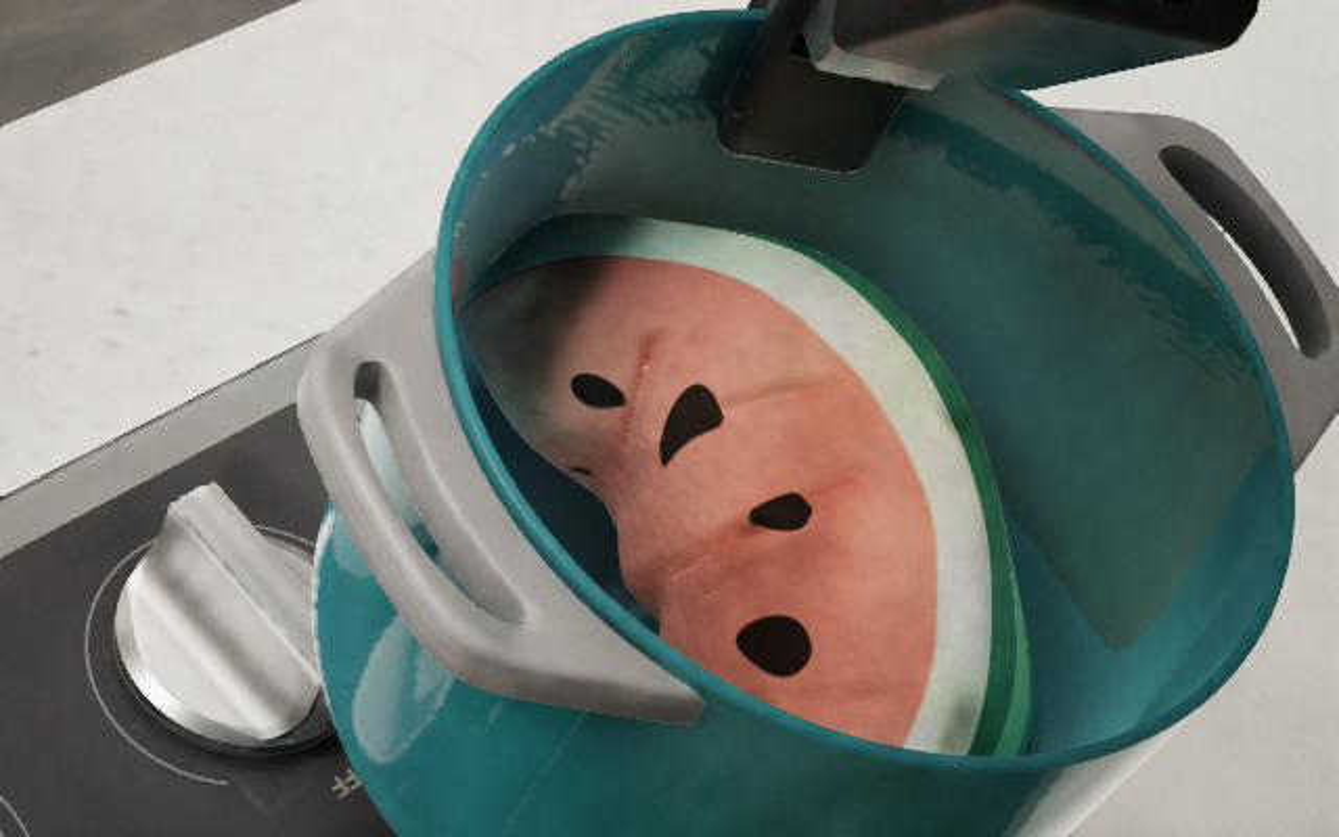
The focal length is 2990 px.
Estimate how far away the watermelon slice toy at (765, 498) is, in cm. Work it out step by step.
Actual size ~ 5.3 cm
Opposite edges: (631, 593), (949, 370)
Size in pixels = sqrt((949 - 631)**2 + (593 - 370)**2) = 388 px
Depth = focal length * actual size / size in pixels = 2990 * 5.3 / 388 = 40.8 cm
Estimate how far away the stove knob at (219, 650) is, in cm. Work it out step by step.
Actual size ~ 4.2 cm
Opposite edges: (197, 487), (233, 755)
Size in pixels = sqrt((233 - 197)**2 + (755 - 487)**2) = 270 px
Depth = focal length * actual size / size in pixels = 2990 * 4.2 / 270 = 46.5 cm
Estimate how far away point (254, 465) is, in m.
0.50
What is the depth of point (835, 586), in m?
0.39
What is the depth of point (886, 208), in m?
0.42
